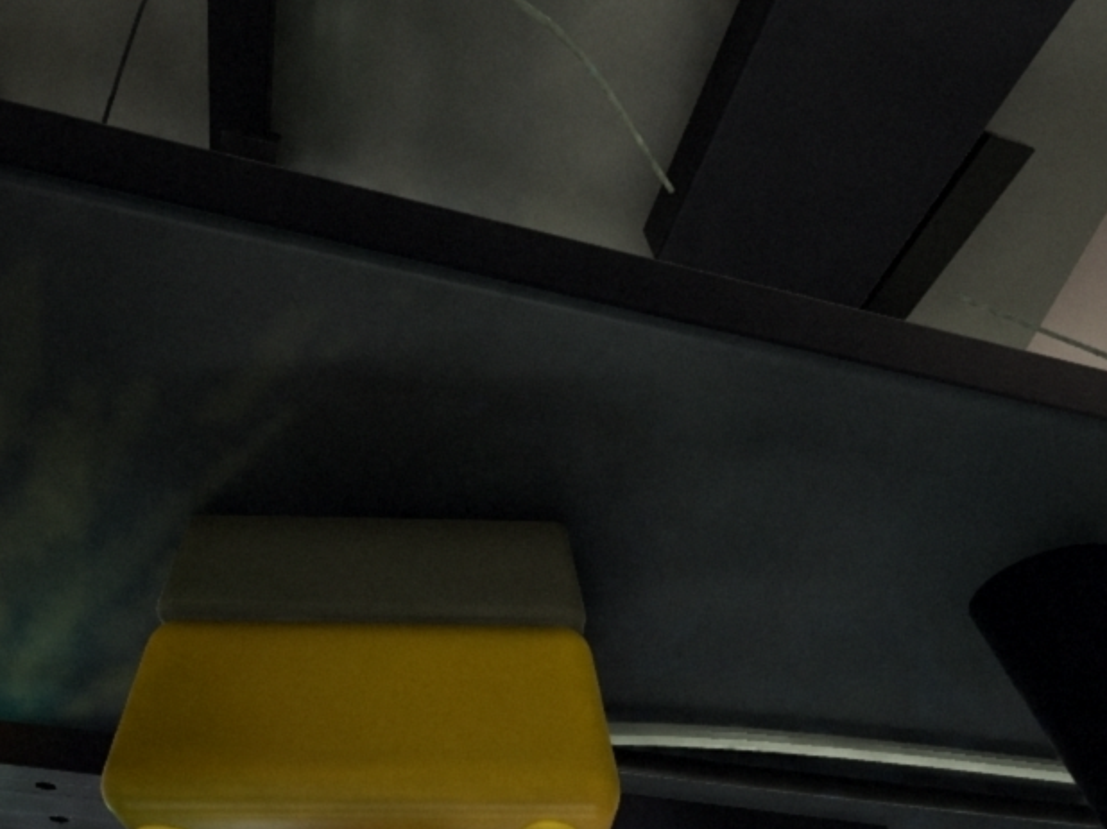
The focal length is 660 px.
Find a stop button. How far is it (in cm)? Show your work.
Location: (274, 774)
Edges: (118, 729), (610, 739)
Apparent size = √((610 - 118)² + (739 - 729)²) = 492 px
Real size ≈ 7.0 cm
Distance = focal length · real size / apparent size = 660 · 7.0 / 492 = 9.4 cm
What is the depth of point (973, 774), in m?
0.202
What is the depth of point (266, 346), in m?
0.102
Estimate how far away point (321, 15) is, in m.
0.717
